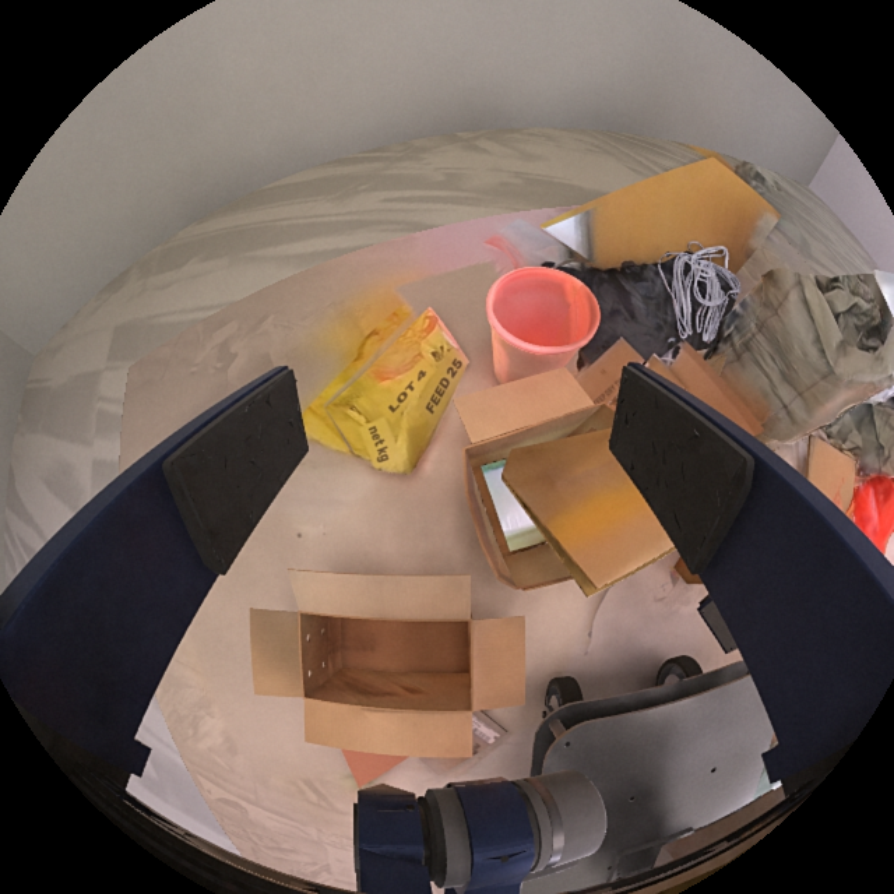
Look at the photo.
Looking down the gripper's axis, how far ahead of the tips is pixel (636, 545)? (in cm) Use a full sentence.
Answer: The fingertips would come level with pixel (636, 545) after a forward move of 18.6 centimetres.
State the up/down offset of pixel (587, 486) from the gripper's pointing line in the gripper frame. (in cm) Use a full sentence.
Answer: For the arm to point straight at pixel (587, 486), its up/down shift in the gripper's own frame is 22.3 centimetres down.
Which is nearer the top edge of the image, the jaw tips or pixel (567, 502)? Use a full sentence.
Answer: The jaw tips are closer to the top edge than pixel (567, 502).
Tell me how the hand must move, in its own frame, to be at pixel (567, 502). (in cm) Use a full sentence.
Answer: The hand-frame displacement from the fingertips to pixel (567, 502) is 14.7 centimetres right, 23.4 centimetres down and 26.4 centimetres forward.
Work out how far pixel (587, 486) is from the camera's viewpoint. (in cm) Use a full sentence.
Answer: From where the picture was taken, pixel (587, 486) is about 44.0 centimetres away.
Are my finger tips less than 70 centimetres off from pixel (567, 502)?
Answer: Yes
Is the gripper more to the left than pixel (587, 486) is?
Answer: Yes
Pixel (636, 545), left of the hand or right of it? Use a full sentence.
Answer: Relative to the gripper, pixel (636, 545) is on the right.
